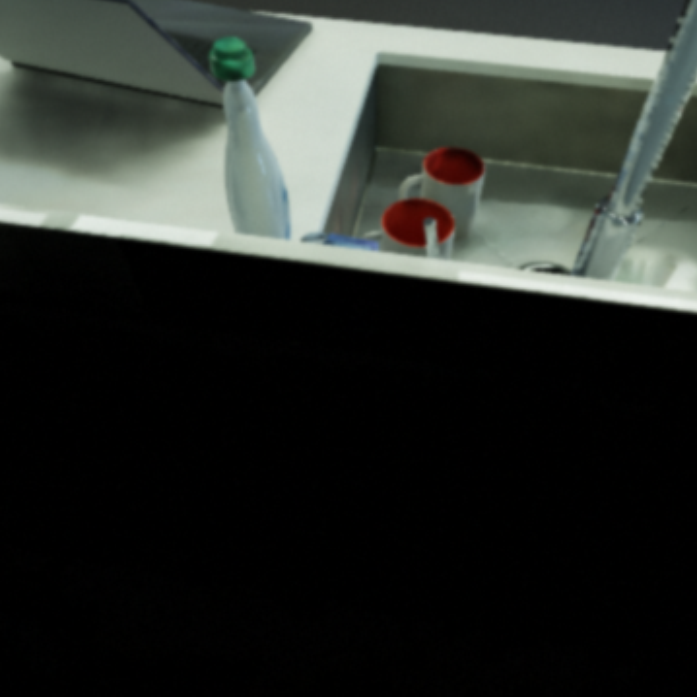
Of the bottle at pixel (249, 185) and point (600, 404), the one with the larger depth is point (600, 404).
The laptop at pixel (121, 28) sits five hundred seventy-one millimetres from the camera.
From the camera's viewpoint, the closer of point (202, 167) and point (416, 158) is point (202, 167).
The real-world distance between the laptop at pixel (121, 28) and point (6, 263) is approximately two hundred forty-eight millimetres.
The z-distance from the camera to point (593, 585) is nine hundred two millimetres.
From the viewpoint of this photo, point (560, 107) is eight hundred fifty-five millimetres away.
